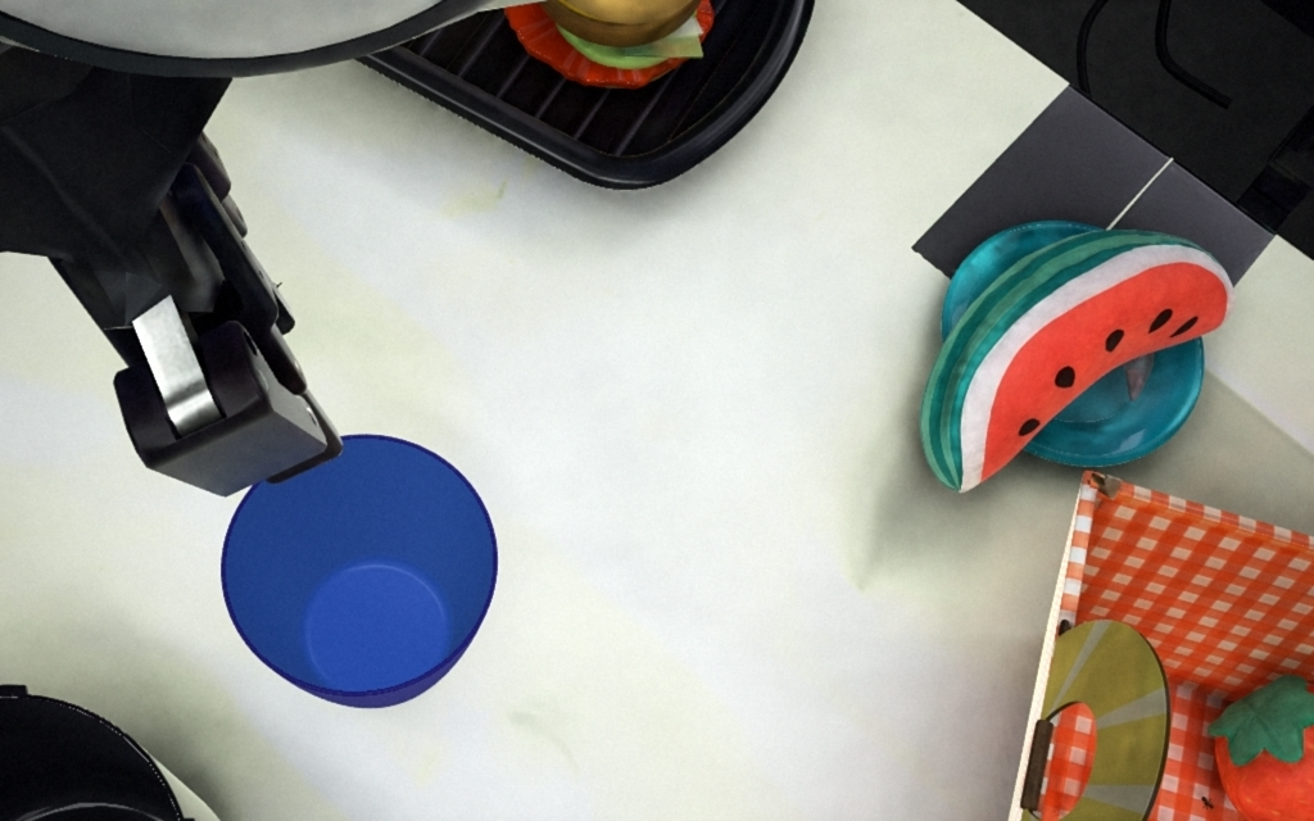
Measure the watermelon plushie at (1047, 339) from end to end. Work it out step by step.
Physical size ≈ 11.9 cm
Endpoints: (920, 423), (1195, 244)
Size in the image = √((1195 − 920)² + (423 − 244)²) = 328 px
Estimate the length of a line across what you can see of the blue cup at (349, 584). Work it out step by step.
Physical size ≈ 8.5 cm
Endpoints: (298, 687), (419, 445)
Size in the image = √((419 − 298)² + (687 − 445)²) = 271 px
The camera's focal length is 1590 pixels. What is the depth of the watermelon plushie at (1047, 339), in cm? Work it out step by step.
Depth = focal length × physical size / size in the image = 1590 × 11.9 / 328 = 57.7 cm
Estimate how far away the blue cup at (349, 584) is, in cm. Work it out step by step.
Depth = focal length × physical size / size in the image = 1590 × 8.5 / 271 = 49.9 cm
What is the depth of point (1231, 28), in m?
1.650
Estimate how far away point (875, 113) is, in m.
0.626
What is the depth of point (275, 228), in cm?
58.0
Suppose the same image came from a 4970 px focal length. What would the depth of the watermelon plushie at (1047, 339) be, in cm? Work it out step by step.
Depth = focal length × physical size / size in the image = 4970 × 11.9 / 328 = 180.3 cm
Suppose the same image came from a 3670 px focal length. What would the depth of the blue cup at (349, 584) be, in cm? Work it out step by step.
Depth = focal length × physical size / size in the image = 3670 × 8.5 / 271 = 115.1 cm
